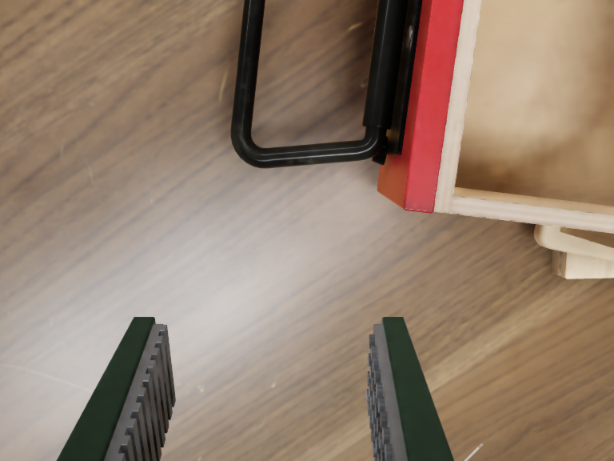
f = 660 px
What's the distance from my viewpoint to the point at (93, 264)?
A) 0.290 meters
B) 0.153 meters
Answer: A)
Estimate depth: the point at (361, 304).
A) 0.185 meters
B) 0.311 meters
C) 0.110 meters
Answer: B)
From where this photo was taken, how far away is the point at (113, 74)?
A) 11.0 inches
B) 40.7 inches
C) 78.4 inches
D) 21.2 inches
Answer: A)
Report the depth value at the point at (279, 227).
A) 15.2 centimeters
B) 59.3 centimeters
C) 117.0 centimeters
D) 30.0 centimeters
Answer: D)
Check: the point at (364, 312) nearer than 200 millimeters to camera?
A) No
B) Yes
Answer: A)
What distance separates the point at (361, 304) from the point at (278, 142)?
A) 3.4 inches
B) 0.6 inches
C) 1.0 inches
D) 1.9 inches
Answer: A)
